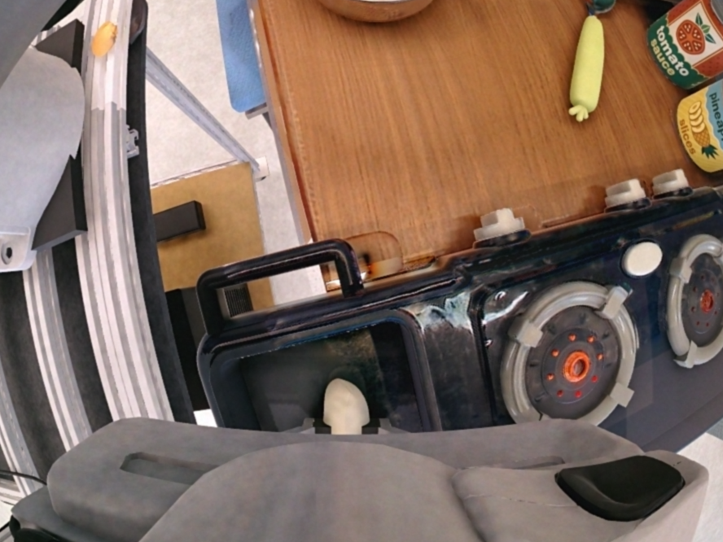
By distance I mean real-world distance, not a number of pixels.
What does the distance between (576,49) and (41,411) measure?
1.783 feet

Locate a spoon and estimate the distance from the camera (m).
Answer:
(590, 34), 0.192 m

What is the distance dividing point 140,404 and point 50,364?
3.31 inches

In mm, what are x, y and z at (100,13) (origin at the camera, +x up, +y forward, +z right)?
(209, 197, -210)

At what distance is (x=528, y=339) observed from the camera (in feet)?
0.50

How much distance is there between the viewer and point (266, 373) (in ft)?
0.63

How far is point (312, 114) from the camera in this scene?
20.5cm

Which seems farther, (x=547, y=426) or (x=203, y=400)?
(x=203, y=400)

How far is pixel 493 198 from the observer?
0.679 feet

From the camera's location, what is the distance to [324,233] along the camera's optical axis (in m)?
0.21

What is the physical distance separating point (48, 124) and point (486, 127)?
0.878 ft

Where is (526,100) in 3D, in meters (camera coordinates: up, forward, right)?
(0.109, 0.207, 0.107)

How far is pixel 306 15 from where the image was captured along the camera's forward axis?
20.4 cm

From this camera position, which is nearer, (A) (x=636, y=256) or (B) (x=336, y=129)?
(A) (x=636, y=256)

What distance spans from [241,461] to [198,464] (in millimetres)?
55

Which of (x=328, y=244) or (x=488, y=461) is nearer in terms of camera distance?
(x=488, y=461)

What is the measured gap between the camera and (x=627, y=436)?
0.16 m

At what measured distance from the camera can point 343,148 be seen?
20.5 centimetres
